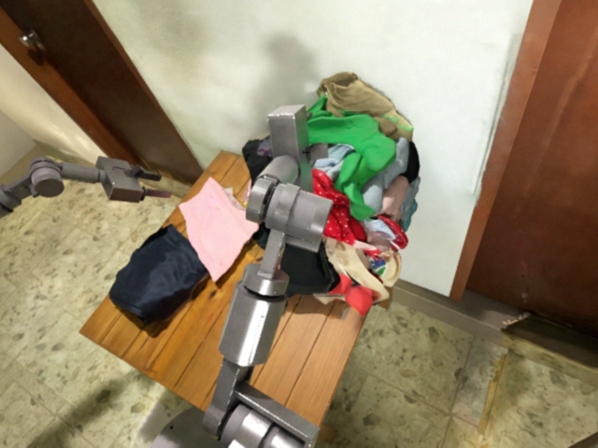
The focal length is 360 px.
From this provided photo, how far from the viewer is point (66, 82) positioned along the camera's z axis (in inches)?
76.76

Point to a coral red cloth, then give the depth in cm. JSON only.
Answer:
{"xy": [363, 301], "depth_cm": 98.5}

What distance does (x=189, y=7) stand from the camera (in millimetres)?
920

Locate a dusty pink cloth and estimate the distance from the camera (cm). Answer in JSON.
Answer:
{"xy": [391, 204], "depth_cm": 85.1}

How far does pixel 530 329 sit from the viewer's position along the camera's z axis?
1.447 metres

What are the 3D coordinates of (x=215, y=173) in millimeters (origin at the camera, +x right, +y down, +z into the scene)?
(-314, -193, 1389)

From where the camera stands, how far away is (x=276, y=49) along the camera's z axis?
891 millimetres

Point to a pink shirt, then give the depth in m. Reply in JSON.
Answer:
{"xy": [229, 234], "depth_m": 1.163}

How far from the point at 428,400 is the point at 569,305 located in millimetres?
679

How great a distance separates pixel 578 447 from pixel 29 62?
282.2cm

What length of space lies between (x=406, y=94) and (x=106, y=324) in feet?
3.538

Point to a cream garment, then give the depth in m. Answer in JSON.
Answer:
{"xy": [341, 252], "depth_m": 0.943}

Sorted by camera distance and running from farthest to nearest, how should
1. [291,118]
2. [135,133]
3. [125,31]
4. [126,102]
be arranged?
1. [135,133]
2. [126,102]
3. [125,31]
4. [291,118]

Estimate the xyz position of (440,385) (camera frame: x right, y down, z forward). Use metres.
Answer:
(0.616, 0.699, 1.533)

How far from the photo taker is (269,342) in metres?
0.480

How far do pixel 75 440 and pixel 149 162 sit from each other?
60.03 inches

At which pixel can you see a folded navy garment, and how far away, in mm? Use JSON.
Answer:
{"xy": [163, 259], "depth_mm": 1153}

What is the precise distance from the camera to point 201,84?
1173 mm

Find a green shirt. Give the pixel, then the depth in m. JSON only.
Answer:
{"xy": [377, 158], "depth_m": 0.793}

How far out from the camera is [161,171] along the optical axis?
2.350m

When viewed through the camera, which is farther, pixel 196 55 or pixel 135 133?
pixel 135 133

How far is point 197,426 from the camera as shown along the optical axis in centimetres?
142.3

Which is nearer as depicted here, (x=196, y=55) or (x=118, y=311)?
(x=196, y=55)
